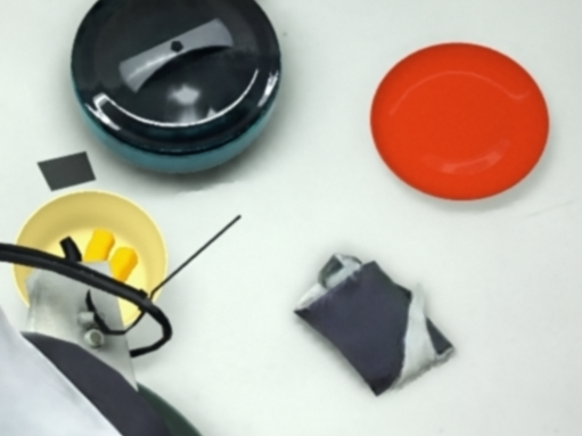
The range from the camera to point (165, 188) is 1.90 m.
The frying pan @ (136, 64) lies at roughly 1.88 m from the camera.
The distance between the lens and the red plate @ (457, 134) is 1.91 m.
As the crow flies, the frying pan @ (136, 64) to the red plate @ (457, 134) is 0.18 m.
The distance between the lens and the dark crumpled rectangle @ (375, 321) is 1.86 m.
Of the two, point (514, 256) and point (96, 276), the one nearest the camera is point (96, 276).
